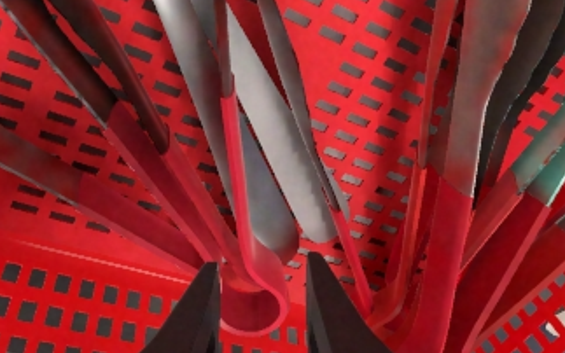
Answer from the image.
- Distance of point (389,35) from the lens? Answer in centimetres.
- 21.6 cm
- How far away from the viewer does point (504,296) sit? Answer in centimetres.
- 26.5 cm
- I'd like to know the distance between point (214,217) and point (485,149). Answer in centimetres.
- 11.4 cm
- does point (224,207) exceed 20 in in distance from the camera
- no
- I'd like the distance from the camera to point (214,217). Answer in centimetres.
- 23.4 cm
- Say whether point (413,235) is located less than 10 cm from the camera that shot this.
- no
